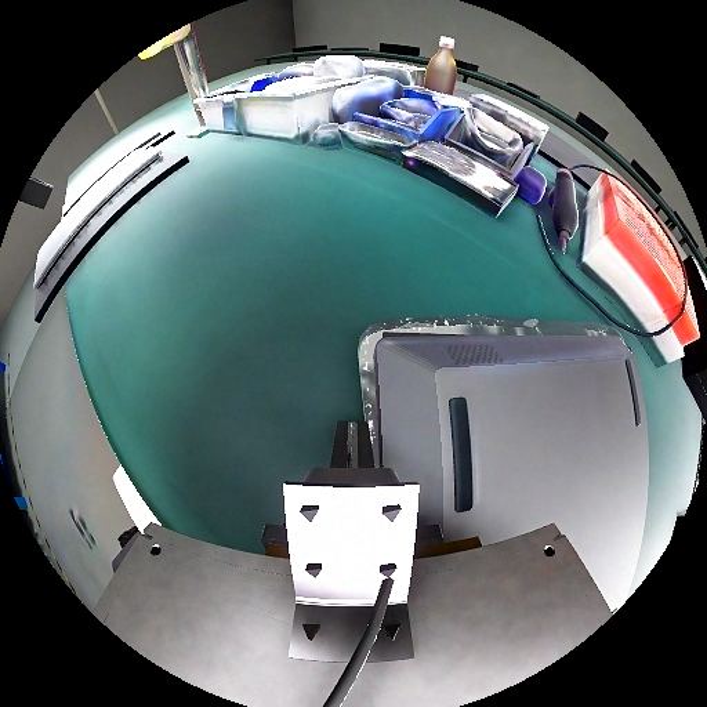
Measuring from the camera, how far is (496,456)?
11.5 centimetres

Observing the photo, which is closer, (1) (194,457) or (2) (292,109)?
(1) (194,457)

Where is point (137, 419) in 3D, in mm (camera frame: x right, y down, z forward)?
(-188, 57, 159)

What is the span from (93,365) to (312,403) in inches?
10.23

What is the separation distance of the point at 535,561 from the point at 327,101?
1.624ft

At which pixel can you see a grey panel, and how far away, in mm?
[130,171], 264 mm

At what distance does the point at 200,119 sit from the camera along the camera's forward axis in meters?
0.332

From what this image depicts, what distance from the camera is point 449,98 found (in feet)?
0.727

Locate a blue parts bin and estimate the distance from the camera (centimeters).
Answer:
(435, 126), 23.8 centimeters

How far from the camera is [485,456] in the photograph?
0.116 m

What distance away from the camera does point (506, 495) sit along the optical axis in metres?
0.108

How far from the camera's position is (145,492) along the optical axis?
139 millimetres

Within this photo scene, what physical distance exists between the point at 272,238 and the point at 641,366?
48.0 centimetres

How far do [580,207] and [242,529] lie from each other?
65.4 centimetres

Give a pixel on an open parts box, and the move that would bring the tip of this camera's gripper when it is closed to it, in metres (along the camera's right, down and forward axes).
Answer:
(511, 119), offset (0.249, -0.422, 0.072)

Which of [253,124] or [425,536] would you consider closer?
[425,536]

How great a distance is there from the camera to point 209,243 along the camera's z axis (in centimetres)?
22.0

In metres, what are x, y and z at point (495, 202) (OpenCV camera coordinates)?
(0.159, -0.169, 0.219)

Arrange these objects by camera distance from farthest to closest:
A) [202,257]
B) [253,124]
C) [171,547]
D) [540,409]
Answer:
[253,124]
[202,257]
[540,409]
[171,547]

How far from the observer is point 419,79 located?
1.028 ft
